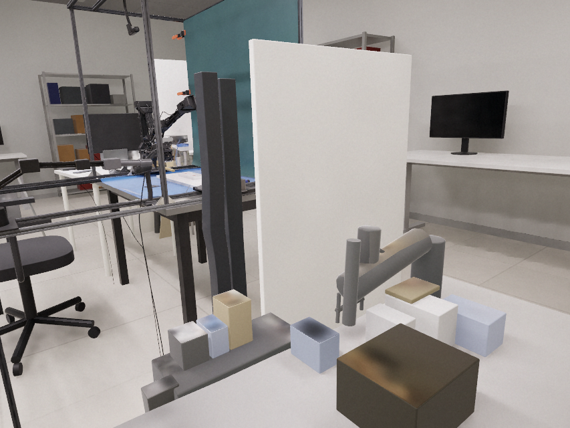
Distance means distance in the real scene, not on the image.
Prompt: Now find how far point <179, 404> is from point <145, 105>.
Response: 211 centimeters

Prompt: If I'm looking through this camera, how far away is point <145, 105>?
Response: 239 centimeters

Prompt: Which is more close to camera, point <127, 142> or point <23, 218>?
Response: point <23, 218>

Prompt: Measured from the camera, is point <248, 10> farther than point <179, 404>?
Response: yes

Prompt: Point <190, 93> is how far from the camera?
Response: 273 centimeters

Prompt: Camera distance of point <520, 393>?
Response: 71 centimeters

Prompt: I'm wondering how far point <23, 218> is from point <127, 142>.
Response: 197 centimeters

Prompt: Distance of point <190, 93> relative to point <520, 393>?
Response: 258 centimeters

